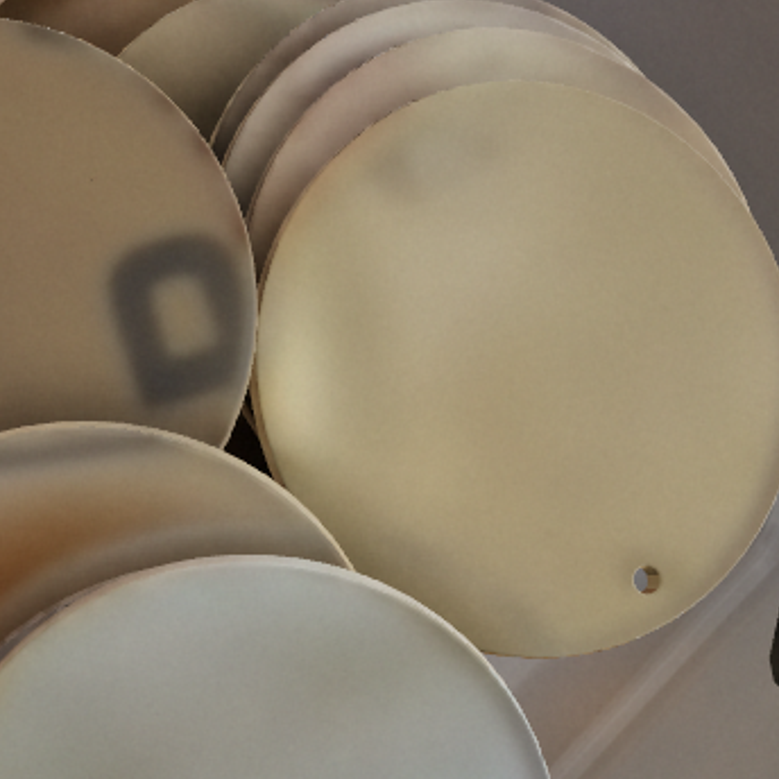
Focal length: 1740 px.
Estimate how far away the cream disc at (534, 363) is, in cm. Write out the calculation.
Real size ≈ 4.8 cm
Edges: (292, 207), (767, 515)
Size in pixels = √((767 − 292)² + (515 − 207)²) = 566 px
Depth = focal length × real size / size in pixels = 1740 × 4.8 / 566 = 14.8 cm
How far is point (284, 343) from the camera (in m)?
0.140
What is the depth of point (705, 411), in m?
0.148
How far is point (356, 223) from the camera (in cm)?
14.2
